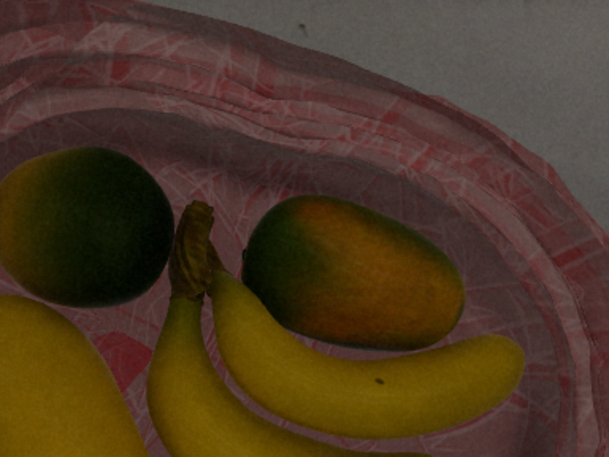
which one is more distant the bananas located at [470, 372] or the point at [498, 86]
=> The point at [498, 86]
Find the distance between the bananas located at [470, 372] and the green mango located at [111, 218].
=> 0.174 m
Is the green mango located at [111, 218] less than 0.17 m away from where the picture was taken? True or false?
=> False
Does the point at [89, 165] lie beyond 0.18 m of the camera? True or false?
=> True
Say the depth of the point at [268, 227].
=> 0.305 m
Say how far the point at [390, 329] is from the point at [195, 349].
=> 0.090 m
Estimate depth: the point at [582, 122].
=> 0.455 m
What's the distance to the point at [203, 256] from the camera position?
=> 0.317 m
